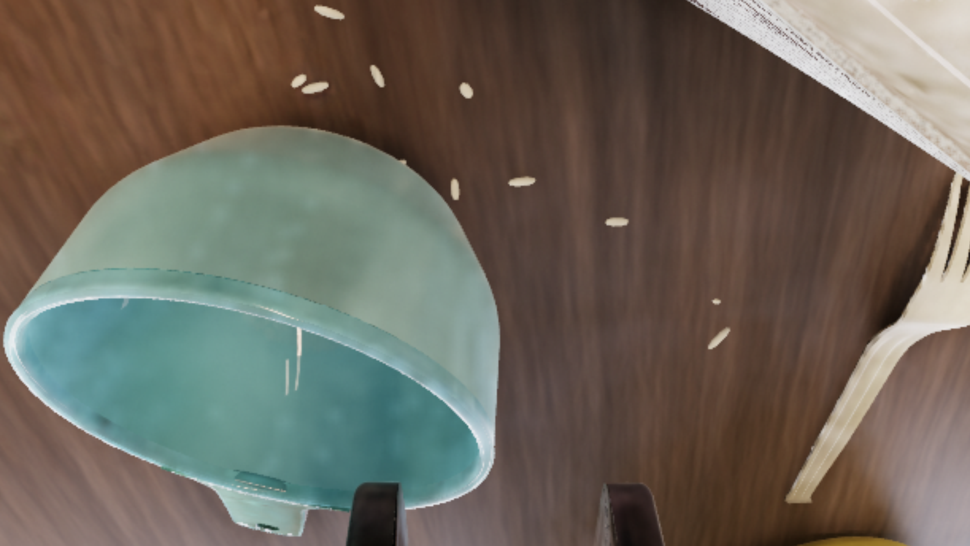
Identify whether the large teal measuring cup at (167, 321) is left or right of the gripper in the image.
Left
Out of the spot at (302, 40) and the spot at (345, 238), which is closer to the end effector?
The spot at (345, 238)
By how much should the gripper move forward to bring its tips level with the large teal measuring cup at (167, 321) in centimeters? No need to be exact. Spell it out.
Six centimetres
